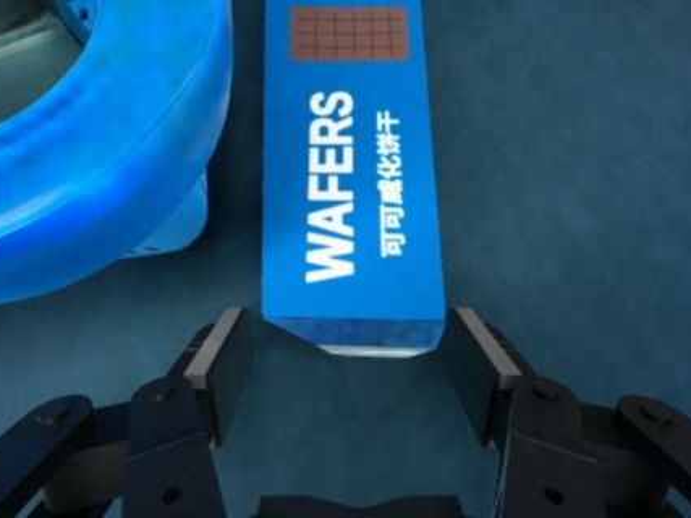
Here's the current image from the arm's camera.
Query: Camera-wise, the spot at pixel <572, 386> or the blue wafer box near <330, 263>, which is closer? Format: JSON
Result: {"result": "blue wafer box near <330, 263>"}
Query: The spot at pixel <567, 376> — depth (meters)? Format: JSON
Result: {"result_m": 0.133}
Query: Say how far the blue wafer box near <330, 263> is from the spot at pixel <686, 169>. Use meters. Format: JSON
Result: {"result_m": 0.171}
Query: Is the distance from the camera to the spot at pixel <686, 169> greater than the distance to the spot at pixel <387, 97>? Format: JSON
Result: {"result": true}
